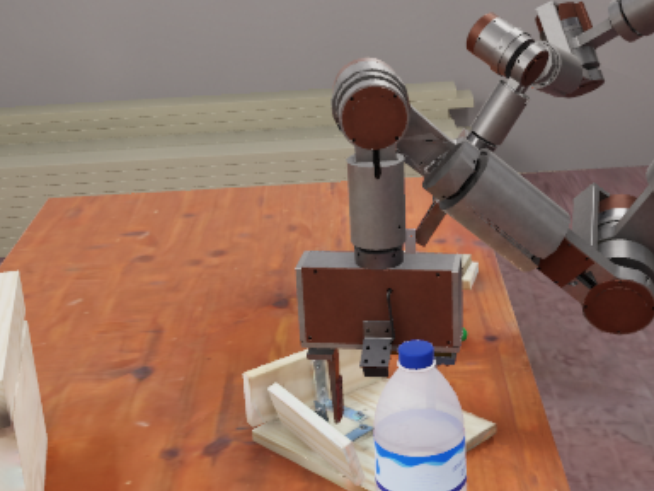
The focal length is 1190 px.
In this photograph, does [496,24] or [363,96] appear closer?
[363,96]

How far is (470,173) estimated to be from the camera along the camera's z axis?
1.092 meters

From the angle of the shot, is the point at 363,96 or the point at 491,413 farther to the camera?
the point at 491,413

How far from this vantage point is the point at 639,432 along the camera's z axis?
293.6 centimetres

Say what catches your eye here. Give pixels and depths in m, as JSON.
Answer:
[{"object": "clear plastic bottle", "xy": [406, 486], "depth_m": 1.005}]

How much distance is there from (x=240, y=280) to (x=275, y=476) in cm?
57.6

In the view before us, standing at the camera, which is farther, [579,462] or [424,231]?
[579,462]

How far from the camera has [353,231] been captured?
1085 mm

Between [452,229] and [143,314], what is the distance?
557 mm

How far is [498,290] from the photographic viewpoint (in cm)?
175.6

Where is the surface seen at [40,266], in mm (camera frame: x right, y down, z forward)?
(-474, 35, 1970)

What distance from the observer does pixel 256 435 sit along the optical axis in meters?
1.389

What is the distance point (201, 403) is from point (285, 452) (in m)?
0.181

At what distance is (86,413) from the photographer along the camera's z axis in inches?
58.65

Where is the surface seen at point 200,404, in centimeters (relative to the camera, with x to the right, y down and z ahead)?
(-15.9, 19.9, 149.0)

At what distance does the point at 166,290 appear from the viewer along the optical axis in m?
1.840

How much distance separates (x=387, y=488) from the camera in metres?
1.018

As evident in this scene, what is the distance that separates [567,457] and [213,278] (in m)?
1.319
